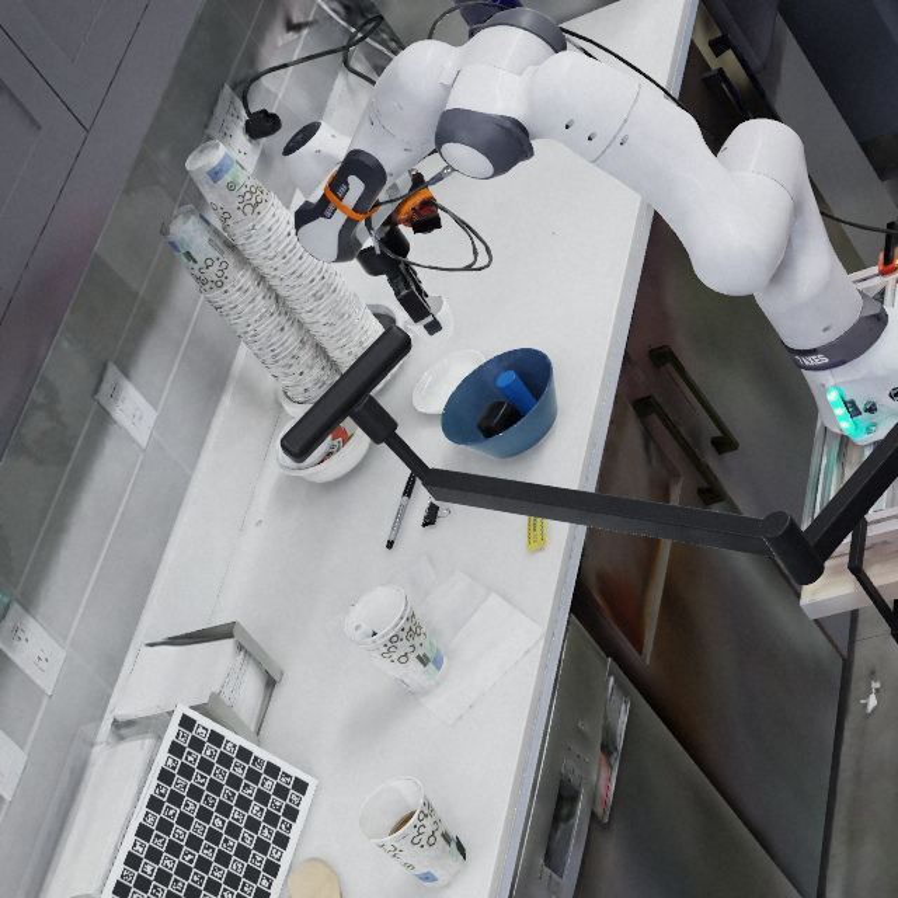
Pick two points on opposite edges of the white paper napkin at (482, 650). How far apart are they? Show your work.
Actual size ~ 16.5 cm
Edges: (432, 709), (518, 610)
Size in the image = sqrt((518 - 432)**2 + (709 - 610)**2) = 131 px
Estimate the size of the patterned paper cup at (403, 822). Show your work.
Actual size ~ 13.5 cm
Edges: (373, 792), (456, 875)
Size in the image = sqrt((456 - 373)**2 + (875 - 792)**2) = 117 px
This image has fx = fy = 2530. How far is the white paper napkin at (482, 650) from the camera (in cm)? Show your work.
Distance = focal length * actual size / size in the image = 2530 * 16.5 / 131 = 318.7 cm
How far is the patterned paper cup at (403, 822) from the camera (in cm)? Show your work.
Distance = focal length * actual size / size in the image = 2530 * 13.5 / 117 = 291.9 cm
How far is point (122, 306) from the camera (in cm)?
360.1
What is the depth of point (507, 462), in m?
3.42
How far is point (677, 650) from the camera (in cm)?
343.8
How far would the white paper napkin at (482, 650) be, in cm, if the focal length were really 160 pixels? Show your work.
Distance = focal length * actual size / size in the image = 160 * 16.5 / 131 = 20.2 cm
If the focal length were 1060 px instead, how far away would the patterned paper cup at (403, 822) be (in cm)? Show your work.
Distance = focal length * actual size / size in the image = 1060 * 13.5 / 117 = 122.3 cm
